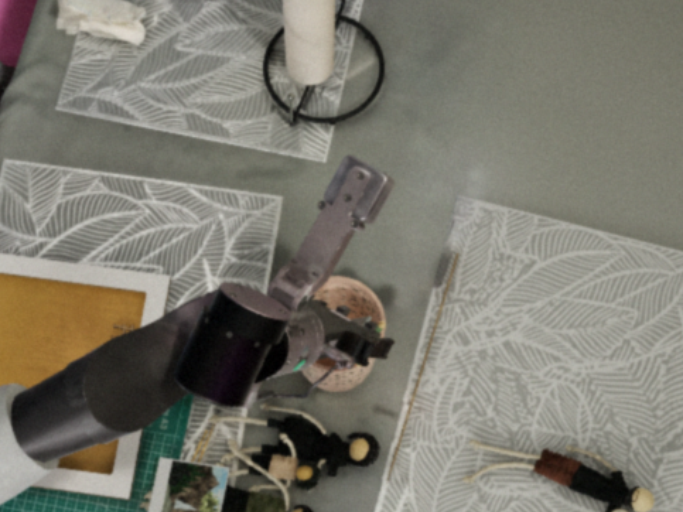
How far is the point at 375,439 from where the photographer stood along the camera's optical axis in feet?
4.544

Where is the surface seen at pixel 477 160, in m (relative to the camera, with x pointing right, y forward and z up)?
(0.145, 1.505, 0.102)

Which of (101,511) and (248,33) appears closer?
(101,511)

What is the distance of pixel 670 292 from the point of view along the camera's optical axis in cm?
145.7

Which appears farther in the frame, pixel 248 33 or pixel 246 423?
pixel 248 33

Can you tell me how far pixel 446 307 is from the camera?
4.758 feet

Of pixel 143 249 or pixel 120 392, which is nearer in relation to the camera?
pixel 120 392

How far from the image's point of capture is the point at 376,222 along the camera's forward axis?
4.861ft

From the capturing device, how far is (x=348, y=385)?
1.389 m

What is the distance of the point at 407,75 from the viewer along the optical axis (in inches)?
60.56

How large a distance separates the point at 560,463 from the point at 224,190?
45.1 cm

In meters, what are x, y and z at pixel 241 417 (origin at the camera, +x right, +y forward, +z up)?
(-0.101, 1.405, -0.163)

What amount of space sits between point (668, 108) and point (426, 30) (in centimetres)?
27.7

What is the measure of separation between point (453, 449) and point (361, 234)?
0.247 m

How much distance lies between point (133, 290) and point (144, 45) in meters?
0.287

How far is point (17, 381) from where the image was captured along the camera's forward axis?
1.416 m

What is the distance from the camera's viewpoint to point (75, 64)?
60.64 inches
